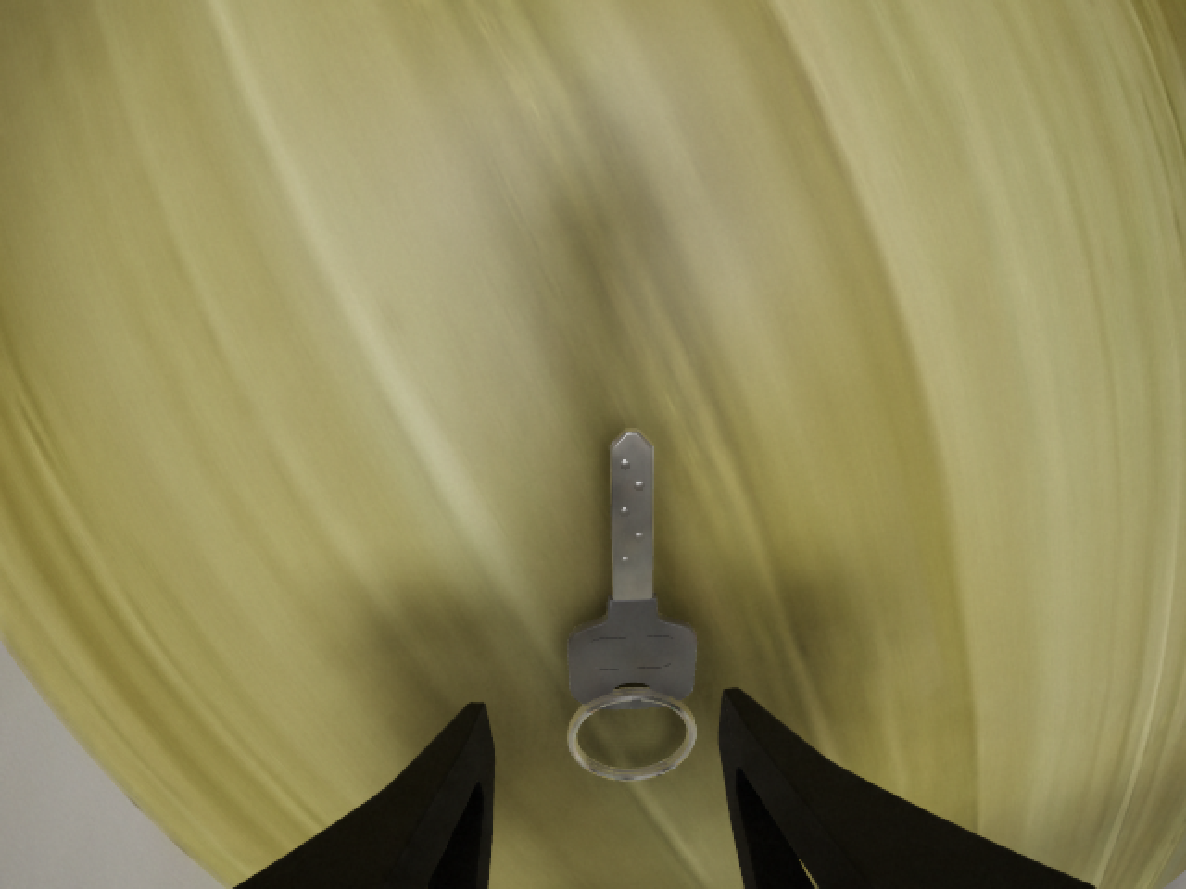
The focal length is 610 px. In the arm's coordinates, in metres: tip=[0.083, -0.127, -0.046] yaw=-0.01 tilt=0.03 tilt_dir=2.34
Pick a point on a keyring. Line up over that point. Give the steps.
Keyring: pixel (658, 658)
Spot straight below the gripper: (603, 672)
Gap right in the image ≈ 0.011 m
Gap up in the image ≈ 0.003 m
Image right, in the arm's axes = (cos(yaw), sin(yaw)) = (cos(-0.01), sin(-0.01)) = (1.000, -0.010)
Image up, in the arm's axes = (-sin(yaw), cos(yaw)) = (0.010, 1.000)
Move = gap right × image right + gap up × image up = 0.011 × (1.000, -0.010) + 0.003 × (0.010, 1.000) = (0.011, 0.003) m
New position = tip + move = (0.083, -0.127) + (0.011, 0.003) = (0.094, -0.124) m
Length of the move = √(0.011² + 0.003²) = 0.011 m
Already lined up (within 0.02 m)? 0.011 < 0.02, so yes
